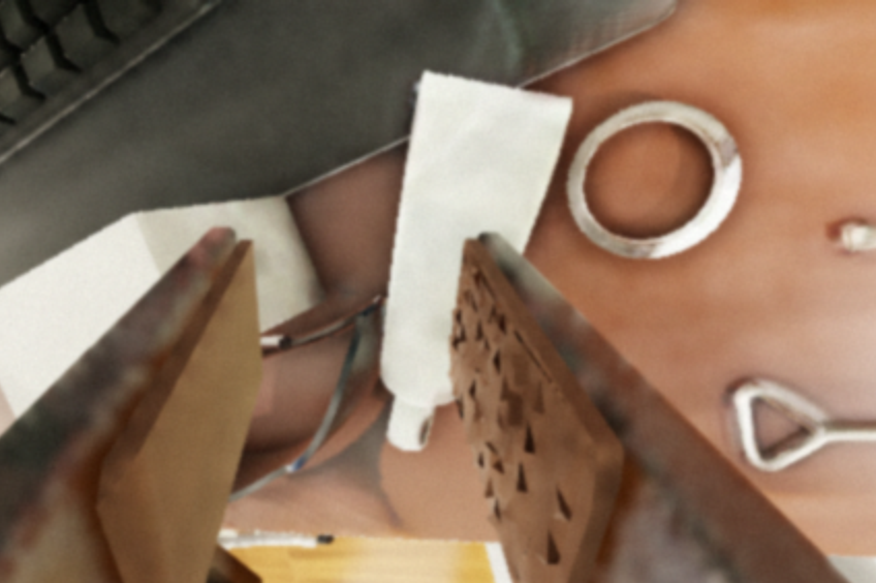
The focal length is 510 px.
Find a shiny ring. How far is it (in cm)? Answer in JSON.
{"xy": [666, 110], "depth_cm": 14.2}
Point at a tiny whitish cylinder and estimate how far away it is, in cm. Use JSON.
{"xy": [862, 236], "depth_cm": 13.7}
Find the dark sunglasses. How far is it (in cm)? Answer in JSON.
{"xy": [368, 356], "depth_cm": 19.1}
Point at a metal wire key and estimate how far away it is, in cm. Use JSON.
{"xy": [746, 426], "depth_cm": 16.1}
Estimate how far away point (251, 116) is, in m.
0.190
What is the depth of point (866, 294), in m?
0.144
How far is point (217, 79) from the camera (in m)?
0.187
